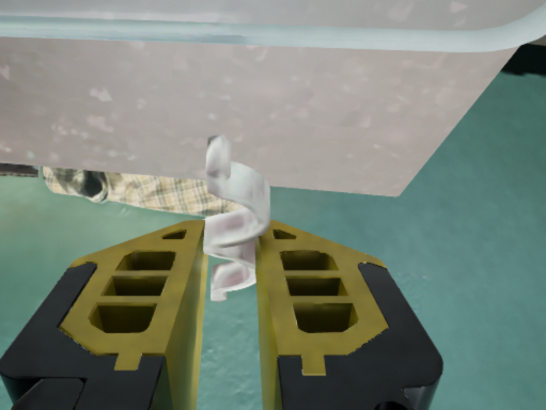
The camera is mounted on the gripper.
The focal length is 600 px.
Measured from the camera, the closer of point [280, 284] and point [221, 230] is point [280, 284].
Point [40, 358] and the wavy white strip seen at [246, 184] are 5.3 cm apart.
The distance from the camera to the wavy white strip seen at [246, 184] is 12.5 cm.
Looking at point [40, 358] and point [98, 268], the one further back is point [98, 268].
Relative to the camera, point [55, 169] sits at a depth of 77.6 cm.
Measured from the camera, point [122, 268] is 12.6 cm away.
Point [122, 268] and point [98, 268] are 0.6 cm apart.
